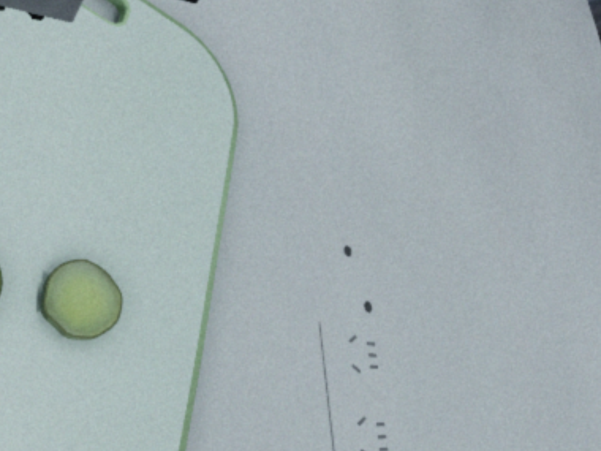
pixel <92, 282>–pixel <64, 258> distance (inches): 0.6
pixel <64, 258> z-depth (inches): 8.0
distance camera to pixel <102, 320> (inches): 8.0
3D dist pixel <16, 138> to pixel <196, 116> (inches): 3.8
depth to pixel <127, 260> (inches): 8.8
